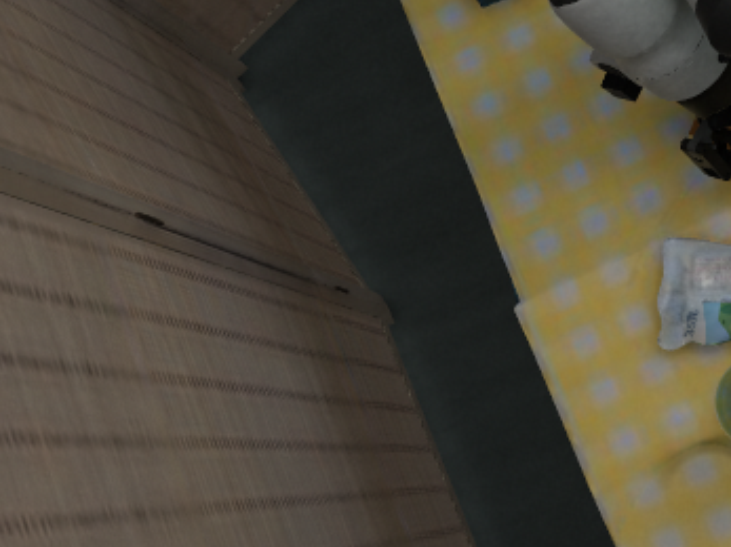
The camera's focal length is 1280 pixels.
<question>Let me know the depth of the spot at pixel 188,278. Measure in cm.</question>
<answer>141</answer>
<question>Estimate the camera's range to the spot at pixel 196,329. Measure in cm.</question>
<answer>137</answer>
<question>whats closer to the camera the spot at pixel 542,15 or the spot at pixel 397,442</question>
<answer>spot at pixel 542,15</answer>
